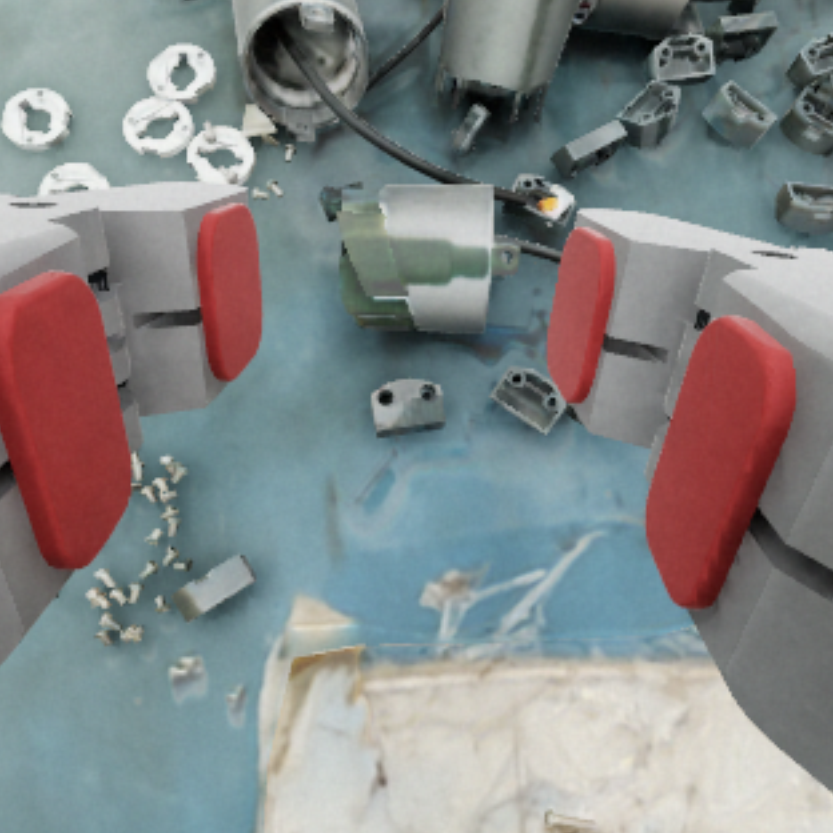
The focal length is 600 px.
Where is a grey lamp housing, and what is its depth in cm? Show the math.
Location: (412, 262)
Edge pixels: (438, 330), (441, 184)
Size in pixels = √((441 - 438)² + (330 - 184)²) = 146 px
Physical size ≈ 4.2 cm
Distance from the camera = focal length × physical size / size in pixels = 600 × 4.2 / 146 = 17.3 cm
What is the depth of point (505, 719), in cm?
18.1
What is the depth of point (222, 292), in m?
0.108
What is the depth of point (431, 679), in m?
0.182
